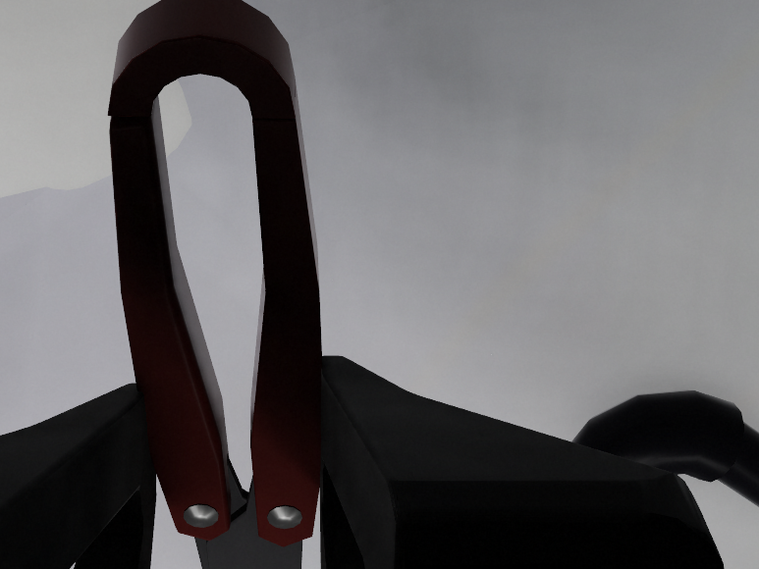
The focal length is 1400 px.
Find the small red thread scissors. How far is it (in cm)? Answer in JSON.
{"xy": [207, 41], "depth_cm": 12.3}
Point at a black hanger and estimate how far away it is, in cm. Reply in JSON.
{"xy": [731, 450], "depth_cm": 21.0}
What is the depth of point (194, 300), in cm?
24.0
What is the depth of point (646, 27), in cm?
18.7
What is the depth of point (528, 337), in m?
0.233
